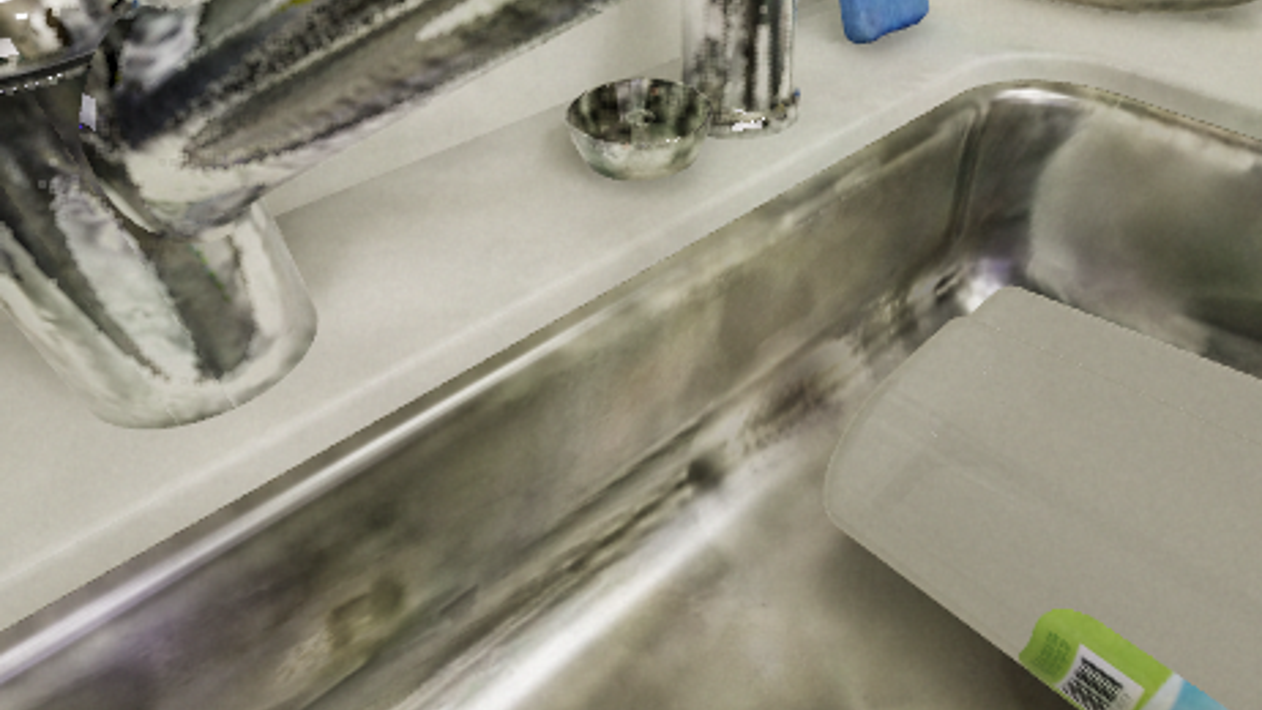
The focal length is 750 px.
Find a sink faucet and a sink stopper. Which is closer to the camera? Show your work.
Sink faucet: pixel (105, 326), depth ≈ 16.6 cm
Sink stopper: pixel (607, 137), depth ≈ 29.0 cm
Depths: 16.6 < 29.0
Closer: sink faucet
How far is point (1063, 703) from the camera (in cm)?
27.8
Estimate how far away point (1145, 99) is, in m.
0.34
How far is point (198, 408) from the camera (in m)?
0.19
